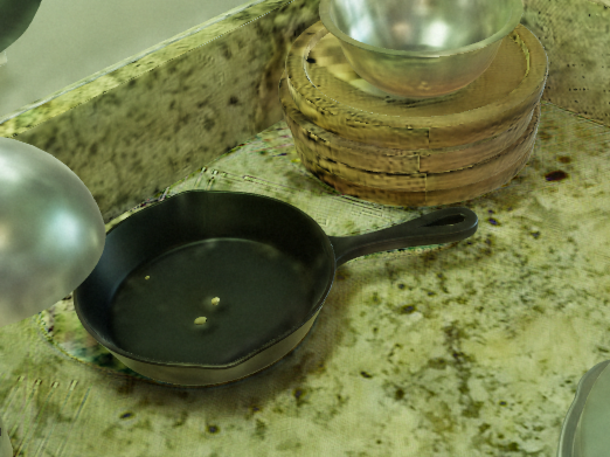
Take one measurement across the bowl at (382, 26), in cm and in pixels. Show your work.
Actual size ≈ 12.2 cm
Edges: (327, 30), (513, 30)
Size in pixels = 513 - 327 = 186 px
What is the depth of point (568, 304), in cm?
61.7
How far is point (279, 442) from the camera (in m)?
0.534
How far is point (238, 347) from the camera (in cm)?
58.5
